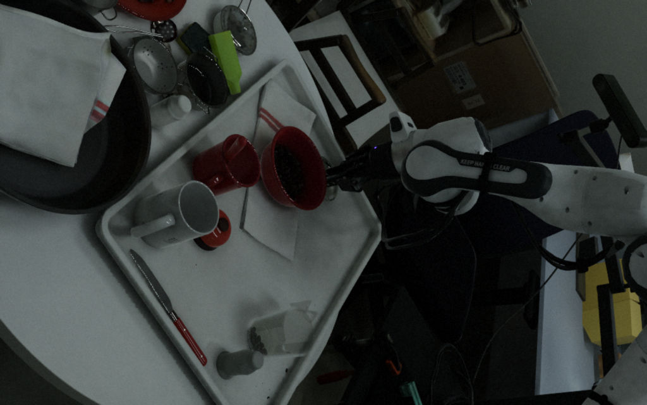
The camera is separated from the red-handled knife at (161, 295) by 3.4 feet.
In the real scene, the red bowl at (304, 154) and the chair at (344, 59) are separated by 3.8 feet, point to point.
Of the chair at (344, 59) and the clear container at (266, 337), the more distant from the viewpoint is the chair.
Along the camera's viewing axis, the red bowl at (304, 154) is 4.5 feet out.
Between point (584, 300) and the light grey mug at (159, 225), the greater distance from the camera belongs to point (584, 300).
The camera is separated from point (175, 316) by 3.4 feet.
